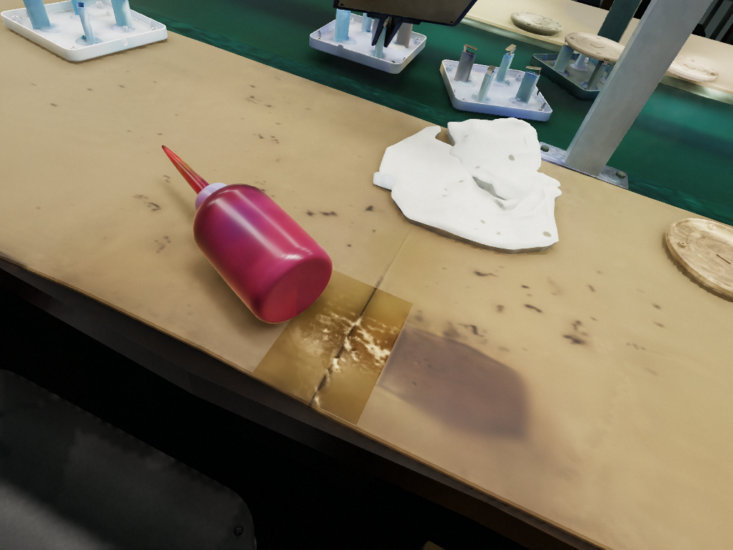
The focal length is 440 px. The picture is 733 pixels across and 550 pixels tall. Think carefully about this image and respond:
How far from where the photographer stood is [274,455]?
0.977 m

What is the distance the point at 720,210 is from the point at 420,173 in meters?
0.373

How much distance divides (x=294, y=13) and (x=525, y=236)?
63.2 cm

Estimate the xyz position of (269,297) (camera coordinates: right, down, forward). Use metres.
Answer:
(-0.062, 0.014, 0.277)

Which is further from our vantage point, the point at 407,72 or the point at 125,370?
the point at 125,370

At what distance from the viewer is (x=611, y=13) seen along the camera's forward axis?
781 mm

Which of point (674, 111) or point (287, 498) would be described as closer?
point (674, 111)

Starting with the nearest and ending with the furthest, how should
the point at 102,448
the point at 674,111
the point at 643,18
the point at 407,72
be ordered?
the point at 643,18, the point at 102,448, the point at 407,72, the point at 674,111

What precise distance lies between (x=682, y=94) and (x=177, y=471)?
1.047 meters

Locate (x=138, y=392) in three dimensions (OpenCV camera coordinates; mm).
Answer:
(-538, 276, 1027)

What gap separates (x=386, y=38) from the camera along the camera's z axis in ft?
1.974

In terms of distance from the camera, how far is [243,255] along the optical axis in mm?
278

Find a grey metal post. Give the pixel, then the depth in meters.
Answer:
(620, 89), 0.462 meters

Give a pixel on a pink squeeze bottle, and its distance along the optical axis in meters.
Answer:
(245, 234), 0.282 meters

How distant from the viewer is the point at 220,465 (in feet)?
3.098

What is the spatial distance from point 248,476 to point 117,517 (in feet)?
1.369

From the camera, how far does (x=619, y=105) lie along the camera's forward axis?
471 mm

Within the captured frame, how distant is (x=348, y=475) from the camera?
97.0 centimetres

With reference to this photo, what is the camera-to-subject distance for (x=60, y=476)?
0.567m

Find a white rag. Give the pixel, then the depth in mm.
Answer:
(520,200), 435 mm
